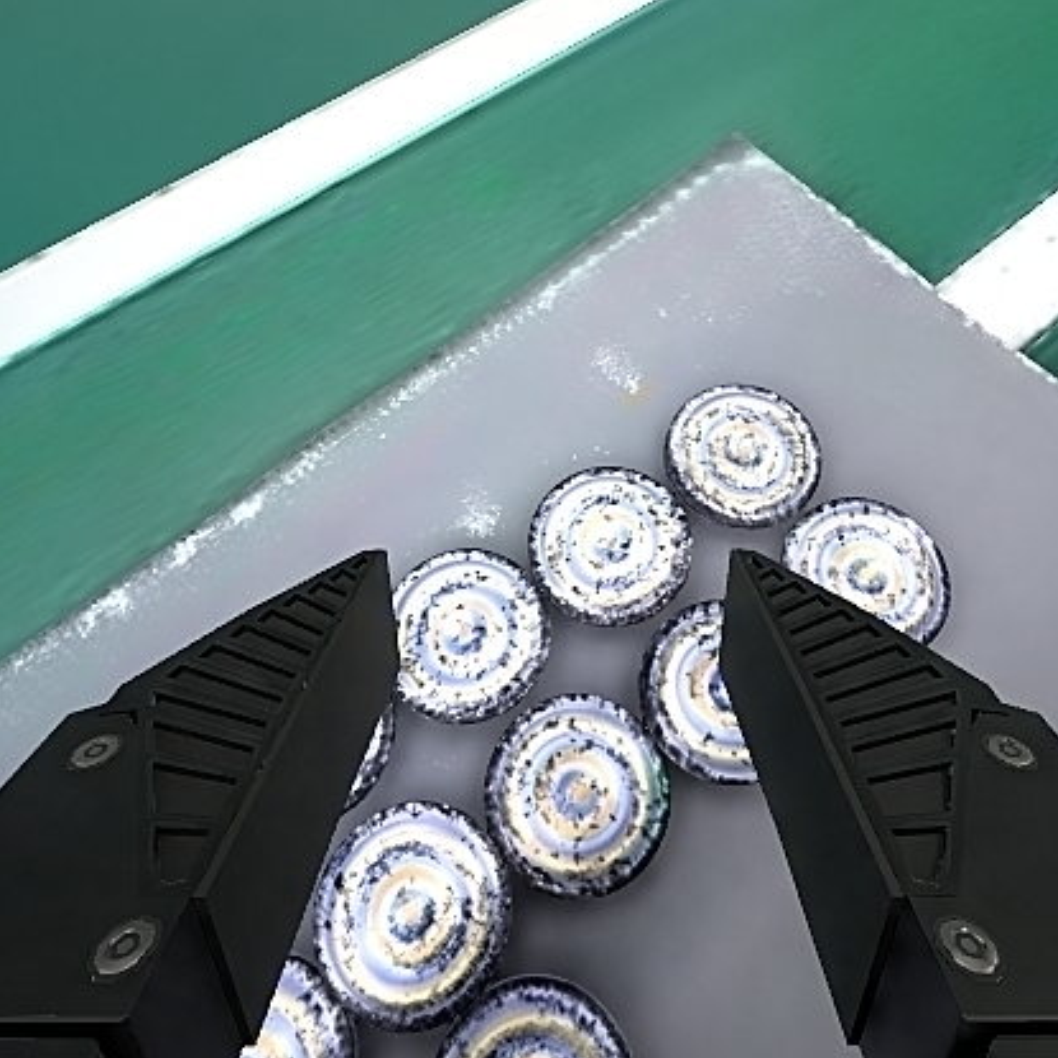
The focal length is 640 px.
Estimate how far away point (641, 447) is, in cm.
20.0
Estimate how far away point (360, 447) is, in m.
0.200
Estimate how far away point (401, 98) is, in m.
0.276
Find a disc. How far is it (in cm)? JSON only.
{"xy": [541, 809], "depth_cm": 15.8}
